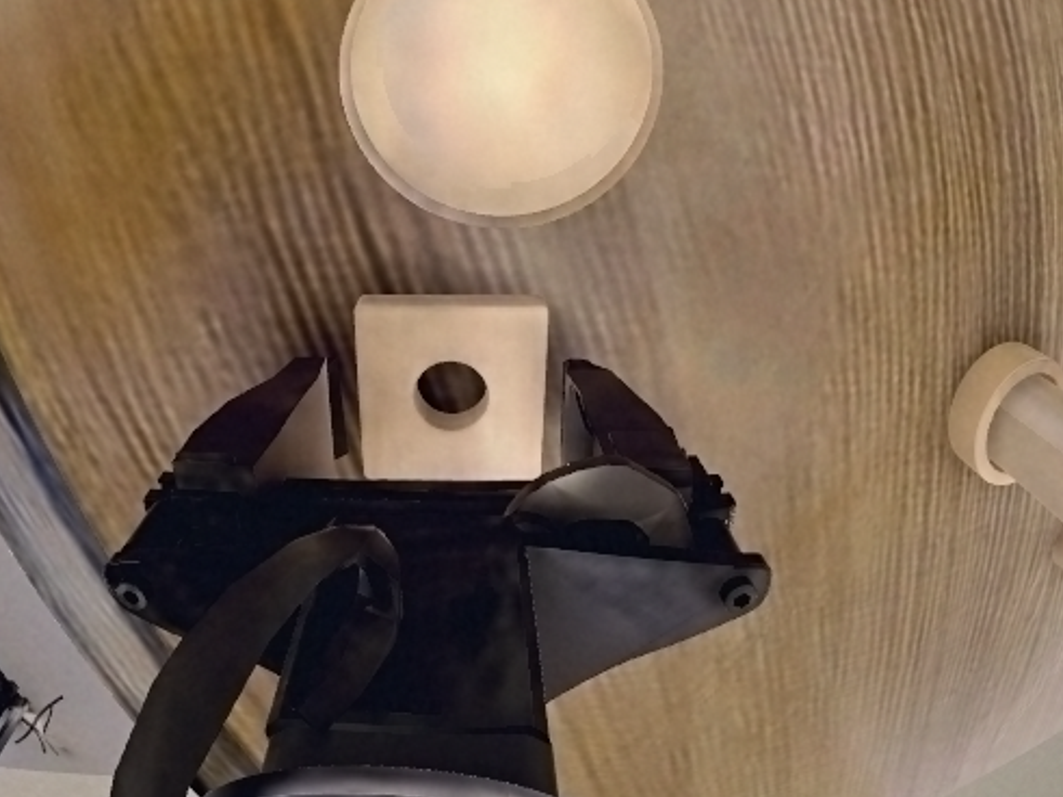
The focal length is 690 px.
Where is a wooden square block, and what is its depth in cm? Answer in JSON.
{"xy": [475, 445], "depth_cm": 16.1}
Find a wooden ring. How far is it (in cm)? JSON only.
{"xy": [973, 429], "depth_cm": 15.7}
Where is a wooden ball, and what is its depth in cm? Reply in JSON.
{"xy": [486, 22], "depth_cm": 7.1}
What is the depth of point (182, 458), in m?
0.101
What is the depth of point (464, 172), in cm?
8.1
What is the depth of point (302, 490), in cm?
11.3
